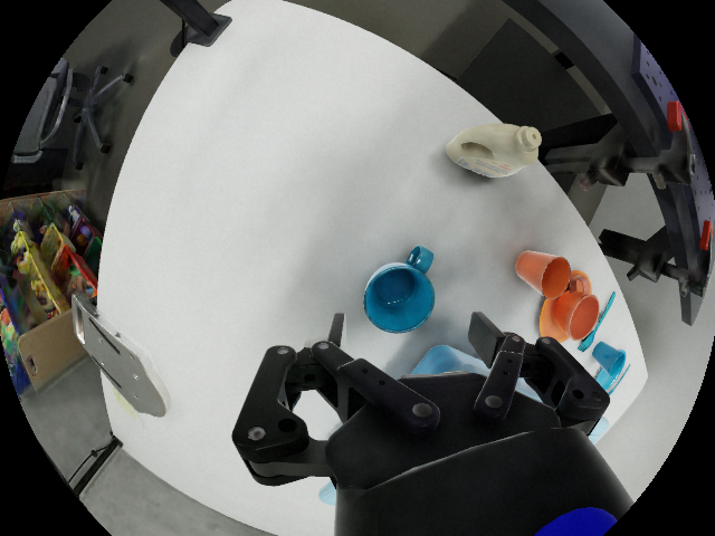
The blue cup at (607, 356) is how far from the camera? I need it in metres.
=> 0.226 m from the camera.
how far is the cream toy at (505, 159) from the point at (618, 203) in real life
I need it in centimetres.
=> Approximately 124.5 cm.
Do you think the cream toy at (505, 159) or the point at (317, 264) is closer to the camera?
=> The nearer one is the cream toy at (505, 159).
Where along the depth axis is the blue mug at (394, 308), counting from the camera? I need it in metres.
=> Somewhere near 0.235 m.
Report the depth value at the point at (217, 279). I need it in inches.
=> It's 9.5 in away.
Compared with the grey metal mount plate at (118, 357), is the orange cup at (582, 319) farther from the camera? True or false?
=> False.
